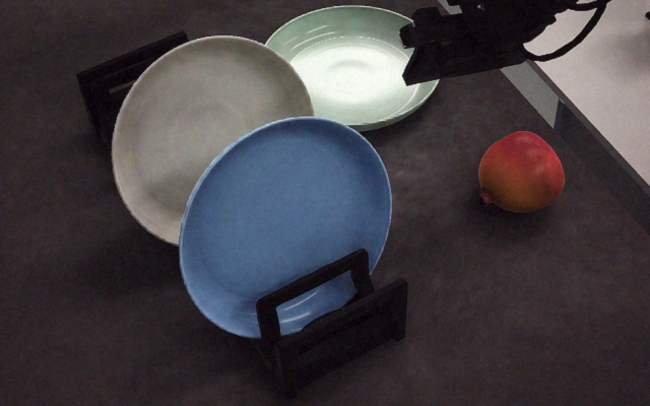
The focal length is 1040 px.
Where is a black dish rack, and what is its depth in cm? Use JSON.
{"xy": [346, 336], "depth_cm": 86.5}
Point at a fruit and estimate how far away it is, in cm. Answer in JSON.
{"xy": [521, 159], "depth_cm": 94.7}
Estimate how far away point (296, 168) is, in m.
0.865
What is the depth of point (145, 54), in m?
1.060
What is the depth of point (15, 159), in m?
1.069
